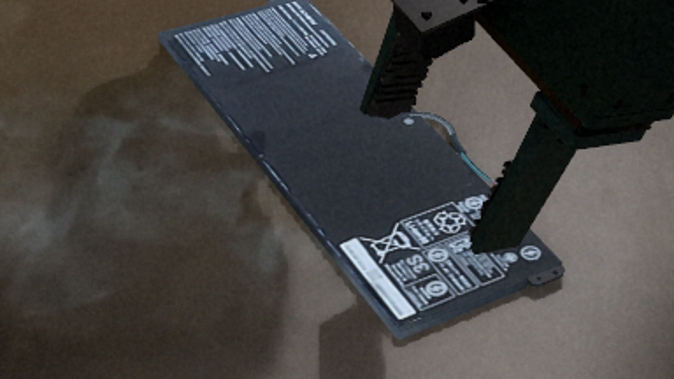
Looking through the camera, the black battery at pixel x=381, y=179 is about 67 centimeters away.
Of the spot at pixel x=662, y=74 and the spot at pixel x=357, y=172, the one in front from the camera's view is the spot at pixel x=662, y=74.
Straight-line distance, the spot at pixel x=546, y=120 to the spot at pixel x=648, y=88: 4 centimeters.
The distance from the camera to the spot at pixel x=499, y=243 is 56 centimeters.
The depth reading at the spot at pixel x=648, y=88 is 48 centimeters.
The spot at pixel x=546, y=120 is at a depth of 50 centimeters.
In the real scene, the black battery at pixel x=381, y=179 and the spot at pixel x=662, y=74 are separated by 22 centimeters, point to point.
